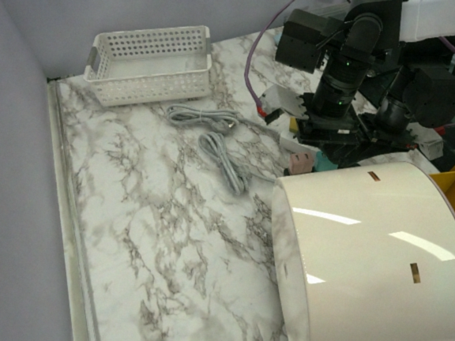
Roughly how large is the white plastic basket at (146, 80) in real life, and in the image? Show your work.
Actual span ≈ 29.5 cm
Edges: (84, 70), (211, 61)
Apparent span = √((211 - 84)² + (70 - 61)²) = 127 px
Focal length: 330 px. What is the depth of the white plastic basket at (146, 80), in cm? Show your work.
Distance = focal length · actual span / apparent span = 330 · 29.5 / 127 = 76.7 cm
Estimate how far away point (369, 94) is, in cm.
85.4
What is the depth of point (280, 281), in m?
0.503
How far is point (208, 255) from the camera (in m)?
0.585
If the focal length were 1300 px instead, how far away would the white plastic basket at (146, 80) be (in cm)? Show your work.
Distance = focal length · actual span / apparent span = 1300 · 29.5 / 127 = 302.0 cm
